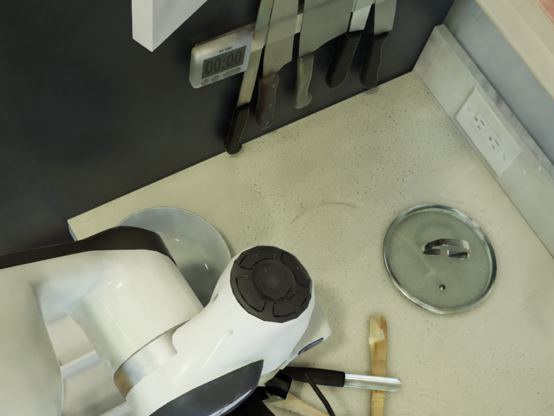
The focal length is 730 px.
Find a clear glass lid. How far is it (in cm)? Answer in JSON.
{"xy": [446, 265], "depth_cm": 108.5}
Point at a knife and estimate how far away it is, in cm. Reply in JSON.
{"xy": [247, 81], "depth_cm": 95.2}
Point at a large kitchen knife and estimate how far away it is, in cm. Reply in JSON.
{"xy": [333, 11], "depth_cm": 91.9}
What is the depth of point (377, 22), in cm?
100.3
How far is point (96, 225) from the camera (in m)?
1.03
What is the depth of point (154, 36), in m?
0.54
